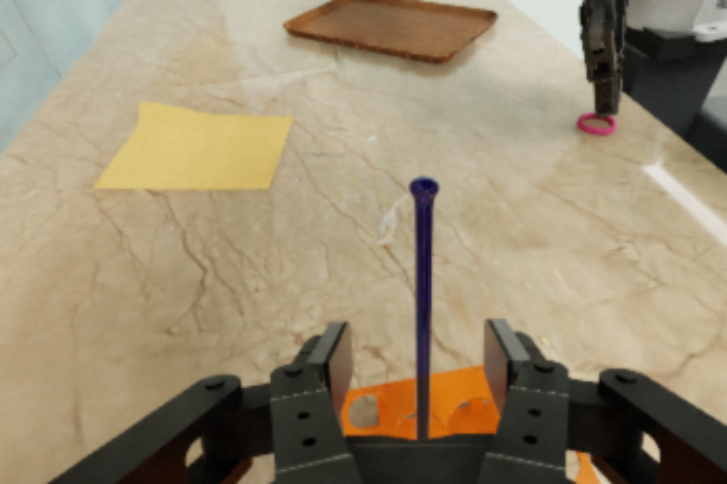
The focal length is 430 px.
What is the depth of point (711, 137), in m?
0.670
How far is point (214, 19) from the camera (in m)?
0.735
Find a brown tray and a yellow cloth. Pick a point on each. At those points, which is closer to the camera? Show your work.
Brown tray: pixel (434, 42), depth ≈ 63.3 cm
Yellow cloth: pixel (153, 151), depth ≈ 44.4 cm
Comparison: 44.4 < 63.3
Closer: yellow cloth
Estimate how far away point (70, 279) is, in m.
0.327
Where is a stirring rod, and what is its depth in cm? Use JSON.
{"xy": [430, 189], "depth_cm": 13.6}
